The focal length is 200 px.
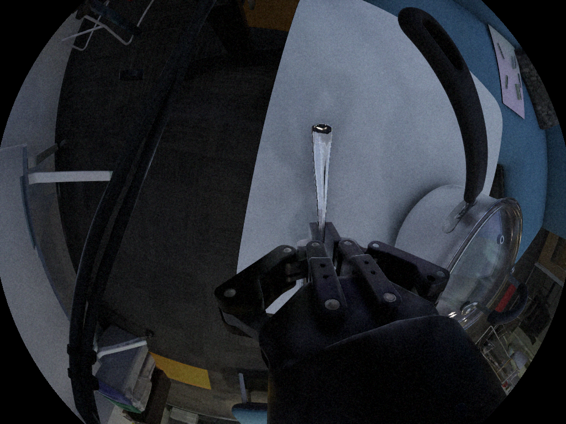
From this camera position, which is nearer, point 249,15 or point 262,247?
point 262,247

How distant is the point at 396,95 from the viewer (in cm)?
16.4

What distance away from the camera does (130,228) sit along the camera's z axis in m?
0.870

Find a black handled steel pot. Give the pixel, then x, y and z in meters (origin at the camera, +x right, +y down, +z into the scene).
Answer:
(450,220), at (0.150, 0.008, 0.136)

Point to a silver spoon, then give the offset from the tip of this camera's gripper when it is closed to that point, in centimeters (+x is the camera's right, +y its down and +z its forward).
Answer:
[320,162], offset (-0.3, -5.7, -2.0)

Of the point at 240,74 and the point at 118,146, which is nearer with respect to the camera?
the point at 240,74

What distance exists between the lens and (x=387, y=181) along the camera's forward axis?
19.5cm

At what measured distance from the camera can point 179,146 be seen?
0.750 metres

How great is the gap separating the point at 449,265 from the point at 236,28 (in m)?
0.600

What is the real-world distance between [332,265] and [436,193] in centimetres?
16.9

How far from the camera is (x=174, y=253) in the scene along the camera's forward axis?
918 millimetres

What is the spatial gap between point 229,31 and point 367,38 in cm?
40.7

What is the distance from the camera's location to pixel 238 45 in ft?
1.417

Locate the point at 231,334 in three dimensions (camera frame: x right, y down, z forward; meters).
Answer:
(-0.341, 0.821, 1.133)

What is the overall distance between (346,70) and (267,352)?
0.225m

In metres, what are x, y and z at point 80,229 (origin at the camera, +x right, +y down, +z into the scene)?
(-1.391, 0.120, 0.865)

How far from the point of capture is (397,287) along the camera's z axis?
0.273ft

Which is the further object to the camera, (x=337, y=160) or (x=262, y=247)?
(x=262, y=247)

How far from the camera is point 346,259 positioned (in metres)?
0.110
